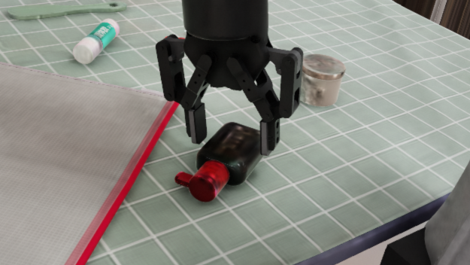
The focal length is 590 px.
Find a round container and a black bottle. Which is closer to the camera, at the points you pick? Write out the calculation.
Round container: at (313, 91), depth ≈ 72.0 cm
Black bottle: at (237, 153), depth ≈ 57.1 cm
Compare the depths: 57.1 < 72.0
Closer to the camera: black bottle
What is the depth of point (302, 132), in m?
0.676
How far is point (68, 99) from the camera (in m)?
0.656
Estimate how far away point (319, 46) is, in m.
0.885
